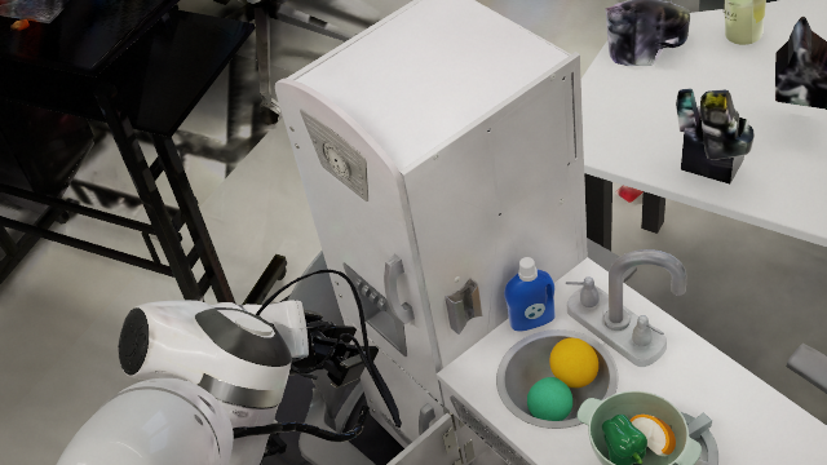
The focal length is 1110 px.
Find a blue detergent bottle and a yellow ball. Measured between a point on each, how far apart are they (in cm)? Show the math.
Blue detergent bottle: pixel (540, 295), depth ≈ 152.8 cm
Yellow ball: pixel (574, 354), depth ≈ 151.3 cm
Difference in the image plane ≈ 9.2 cm
Depth difference = 152.8 − 151.3 = 1.5 cm
Straight-line distance = √(difference in the image plane² + depth difference²) = √(9.2² + 1.5²) = 9.3 cm
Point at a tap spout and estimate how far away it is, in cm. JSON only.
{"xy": [614, 305], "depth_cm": 151.2}
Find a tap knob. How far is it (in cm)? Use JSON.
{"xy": [589, 300], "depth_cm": 155.8}
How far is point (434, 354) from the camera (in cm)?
153.2
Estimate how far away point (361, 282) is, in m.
1.589
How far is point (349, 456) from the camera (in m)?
1.743
